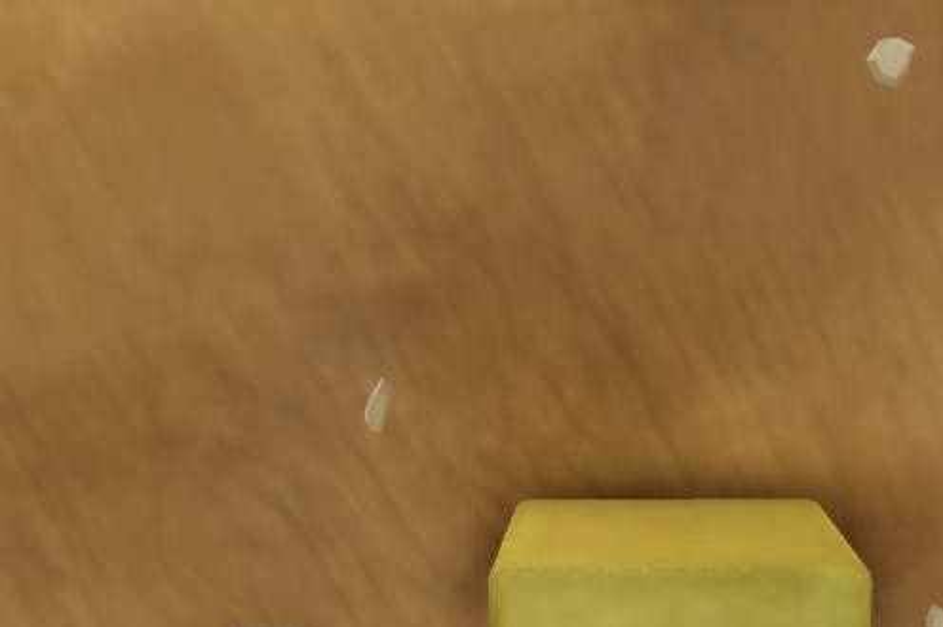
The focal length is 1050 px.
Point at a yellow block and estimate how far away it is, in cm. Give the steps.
Position in the image: (569, 605)
Edge pixels: (490, 621), (870, 621)
Size in pixels = 870 - 490 = 380 px
Physical size ≈ 3.7 cm
Depth = focal length · physical size / size in pixels = 1050 · 3.7 / 380 = 10.2 cm
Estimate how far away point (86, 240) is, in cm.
12.6
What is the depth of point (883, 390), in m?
0.128
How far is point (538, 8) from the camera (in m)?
0.121
